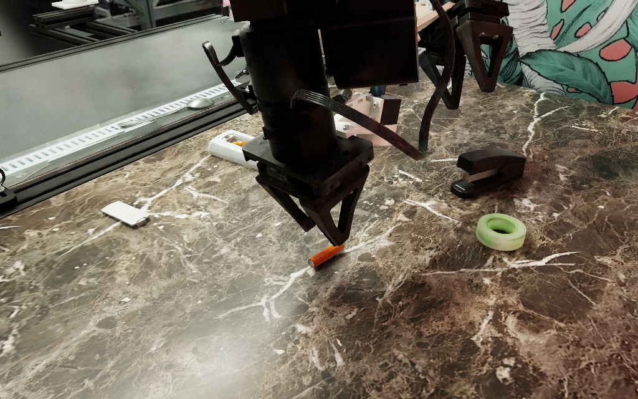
Q1. The green tape roll @ (483, 222) closer than the silver spoon @ (201, 102)?
1) Yes
2) No
A1. 1

Q2. Need depth of the black stapler @ (479, 169) from the camera.
1) 27cm
2) 59cm
A2. 2

Q3. The spot at pixel (470, 22) is how far from the camera?
1) 17cm
2) 31cm
3) 100cm
4) 56cm
A3. 4

